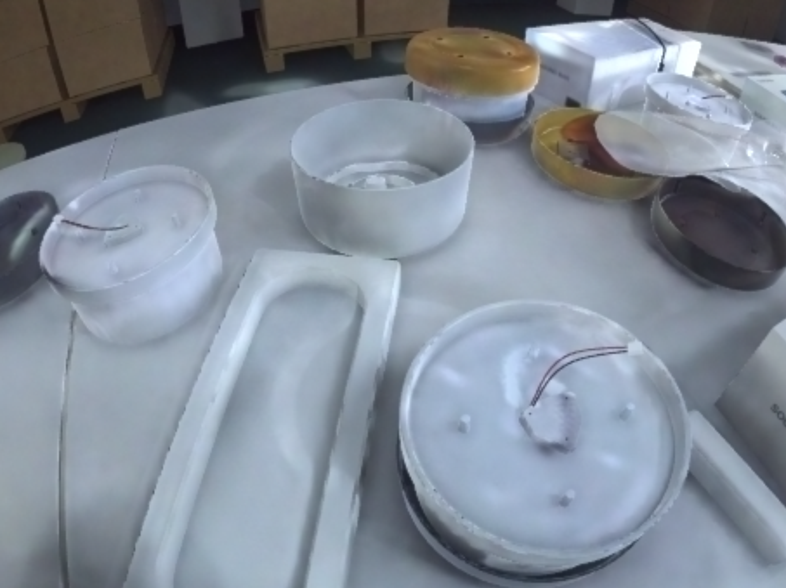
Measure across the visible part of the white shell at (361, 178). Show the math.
Physical size ≈ 15.6 cm
Edges: (294, 178), (470, 178)
Apparent size = 470 - 294 = 176 px
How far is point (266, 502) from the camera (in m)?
0.30
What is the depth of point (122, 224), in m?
0.38
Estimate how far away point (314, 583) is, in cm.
24.4
